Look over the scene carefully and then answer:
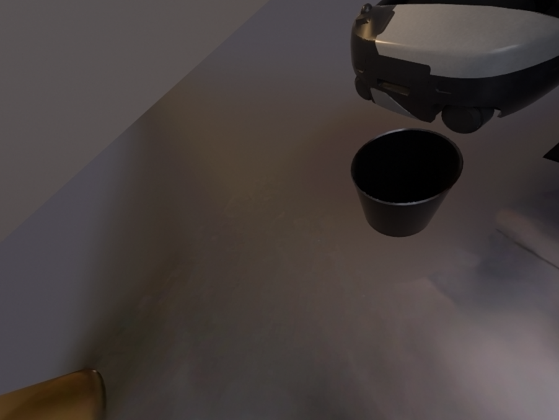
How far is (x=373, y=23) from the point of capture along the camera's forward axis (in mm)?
787

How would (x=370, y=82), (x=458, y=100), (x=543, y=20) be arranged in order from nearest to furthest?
(x=543, y=20)
(x=458, y=100)
(x=370, y=82)

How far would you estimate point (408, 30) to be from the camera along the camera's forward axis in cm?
69.6

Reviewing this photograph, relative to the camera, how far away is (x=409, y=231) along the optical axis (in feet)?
2.283

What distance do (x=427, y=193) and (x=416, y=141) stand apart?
217 mm

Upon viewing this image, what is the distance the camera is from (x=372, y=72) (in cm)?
85.2

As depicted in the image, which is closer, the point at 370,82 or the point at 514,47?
the point at 514,47

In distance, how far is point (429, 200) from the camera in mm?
512

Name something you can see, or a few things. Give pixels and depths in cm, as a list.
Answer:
- black waste bin [398,178]: 80.2 cm

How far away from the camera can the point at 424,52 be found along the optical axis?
0.660 meters

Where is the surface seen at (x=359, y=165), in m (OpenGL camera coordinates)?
(0.266, 0.152, -0.688)

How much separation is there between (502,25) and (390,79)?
0.295 m

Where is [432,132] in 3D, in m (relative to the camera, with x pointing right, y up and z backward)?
(0.429, 0.219, -0.582)

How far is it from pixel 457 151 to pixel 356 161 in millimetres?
243

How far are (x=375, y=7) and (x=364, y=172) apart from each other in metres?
0.652

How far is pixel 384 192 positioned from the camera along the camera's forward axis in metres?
0.843

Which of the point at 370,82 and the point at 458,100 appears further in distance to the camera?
the point at 370,82

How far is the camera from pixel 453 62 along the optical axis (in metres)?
0.622
